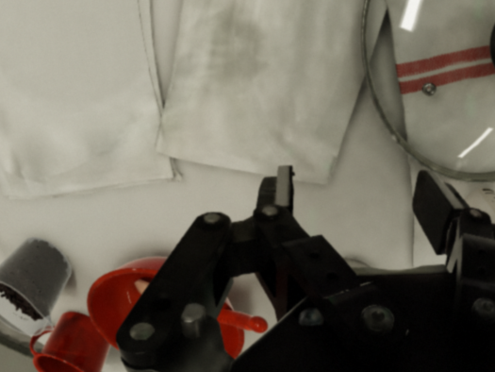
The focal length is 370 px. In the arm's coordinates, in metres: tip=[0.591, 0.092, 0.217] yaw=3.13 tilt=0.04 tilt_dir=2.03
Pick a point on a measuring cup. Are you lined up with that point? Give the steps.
Measuring cup: at (52, 269)
Going straight down, the gripper lands at: (325, 105)
Error right in the picture ≈ -0.269 m
Error up in the picture ≈ -0.171 m
Picture right, in the arm's axes = (cos(yaw), sin(yaw)) = (cos(3.13), sin(3.13)) = (-1.000, 0.012)
Picture up, in the arm's axes = (-sin(yaw), cos(yaw)) = (-0.012, -1.000)
Move = error right × picture right + error up × picture up = -0.269 × (-1.000, 0.012) + (-0.171) × (-0.012, -1.000) = (0.271, 0.168) m
Goal = tip + move = (0.591, 0.092) + (0.271, 0.168) = (0.862, 0.260) m
Length of the move = √(0.271² + 0.168²) = 0.319 m
Lined up (within 0.02 m)? 0.319 ≥ 0.02, so no
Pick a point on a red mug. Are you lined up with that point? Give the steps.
Red mug: at (67, 347)
Going straight down, the gripper lands at: (325, 105)
Error right in the picture ≈ -0.276 m
Error up in the picture ≈ -0.274 m
Picture right, in the arm's axes = (cos(yaw), sin(yaw)) = (cos(3.13), sin(3.13)) = (-1.000, 0.012)
Picture up, in the arm's axes = (-sin(yaw), cos(yaw)) = (-0.012, -1.000)
Move = error right × picture right + error up × picture up = -0.276 × (-1.000, 0.012) + (-0.274) × (-0.012, -1.000) = (0.279, 0.271) m
Goal = tip + move = (0.591, 0.092) + (0.279, 0.271) = (0.870, 0.363) m
Length of the move = √(0.279² + 0.271²) = 0.389 m
Lined up (within 0.02 m)? 0.389 ≥ 0.02, so no
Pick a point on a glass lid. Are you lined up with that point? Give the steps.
Glass lid: at (459, 95)
Going straight down, the gripper lands at: (325, 105)
Error right in the picture ≈ 0.095 m
Error up in the picture ≈ 0.022 m
Picture right, in the arm's axes = (cos(yaw), sin(yaw)) = (cos(3.13), sin(3.13)) = (-1.000, 0.012)
Picture up, in the arm's axes = (-sin(yaw), cos(yaw)) = (-0.012, -1.000)
Move = error right × picture right + error up × picture up = 0.095 × (-1.000, 0.012) + 0.022 × (-0.012, -1.000) = (-0.095, -0.021) m
Goal = tip + move = (0.591, 0.092) + (-0.095, -0.021) = (0.496, 0.071) m
Length of the move = √((-0.095)² + (-0.021)²) = 0.097 m
Lined up (within 0.02 m)? 0.097 ≥ 0.02, so no
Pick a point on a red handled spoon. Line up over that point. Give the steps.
Red handled spoon: at (258, 323)
Going straight down, the gripper lands at: (325, 105)
Error right in the picture ≈ -0.046 m
Error up in the picture ≈ -0.141 m
Picture right, in the arm's axes = (cos(yaw), sin(yaw)) = (cos(3.13), sin(3.13)) = (-1.000, 0.012)
Picture up, in the arm's axes = (-sin(yaw), cos(yaw)) = (-0.012, -1.000)
Move = error right × picture right + error up × picture up = -0.046 × (-1.000, 0.012) + (-0.141) × (-0.012, -1.000) = (0.048, 0.140) m
Goal = tip + move = (0.591, 0.092) + (0.048, 0.140) = (0.639, 0.232) m
Length of the move = √(0.048² + 0.140²) = 0.148 m
Lined up before moving (within 0.02 m)? 0.148 ≥ 0.02, so no
